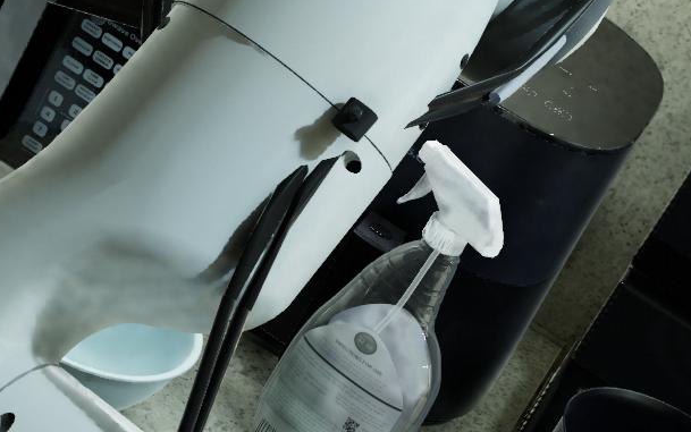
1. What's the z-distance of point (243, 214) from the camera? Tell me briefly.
The distance from the camera to point (243, 214) is 0.94 m.
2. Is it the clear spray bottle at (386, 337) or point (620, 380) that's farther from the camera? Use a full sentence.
Ranking the clear spray bottle at (386, 337) and point (620, 380) by depth, the farther comes out as point (620, 380).
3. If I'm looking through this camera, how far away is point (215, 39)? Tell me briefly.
The depth of point (215, 39) is 0.95 m.
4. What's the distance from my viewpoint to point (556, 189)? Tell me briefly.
The range from the camera to point (556, 189) is 1.90 m.
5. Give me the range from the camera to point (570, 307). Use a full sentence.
From where the picture was taken, point (570, 307) is about 2.23 m away.
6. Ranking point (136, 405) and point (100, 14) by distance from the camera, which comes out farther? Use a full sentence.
Of point (136, 405) and point (100, 14), the one farther from the camera is point (136, 405).
